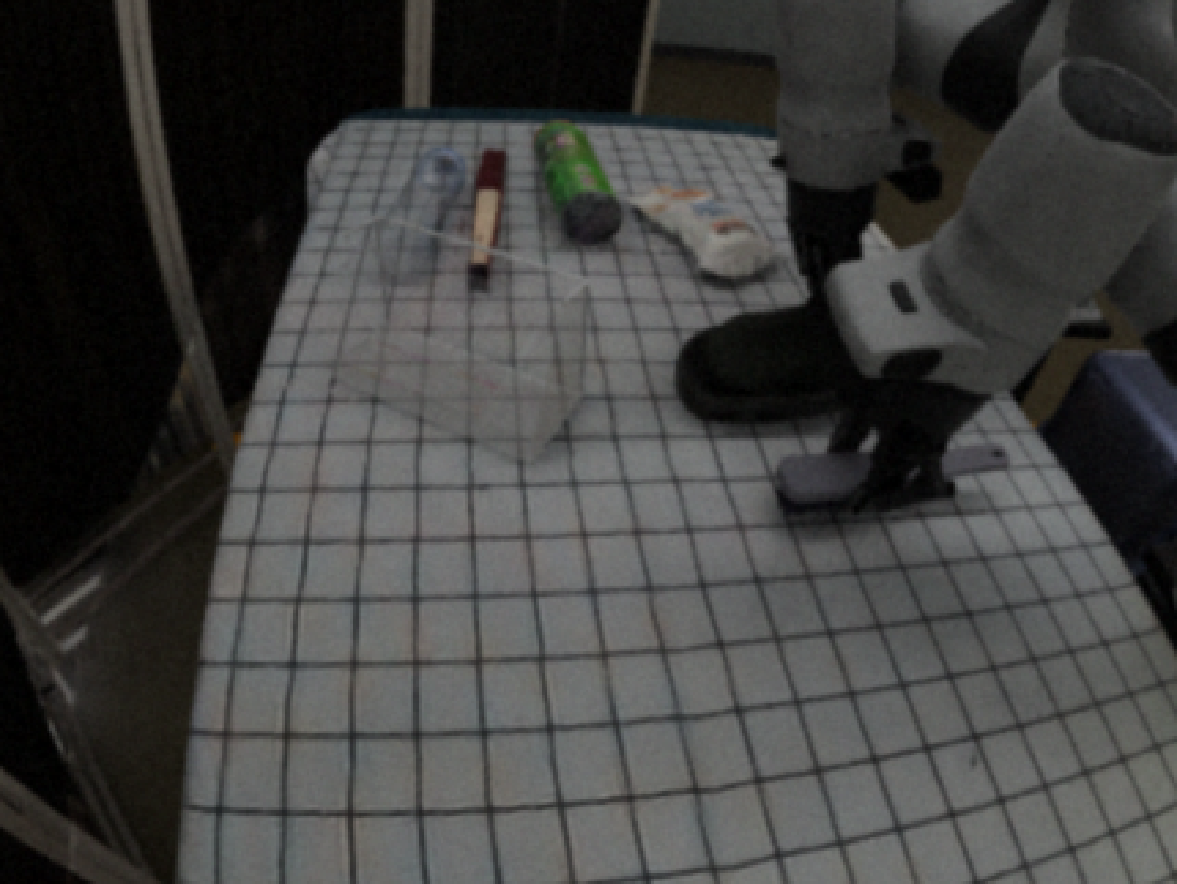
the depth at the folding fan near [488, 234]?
29.2 inches
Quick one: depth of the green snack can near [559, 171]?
31.4 inches
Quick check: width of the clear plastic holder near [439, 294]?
5.5 inches
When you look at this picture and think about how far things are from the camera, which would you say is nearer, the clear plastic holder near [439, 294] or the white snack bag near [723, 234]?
The clear plastic holder
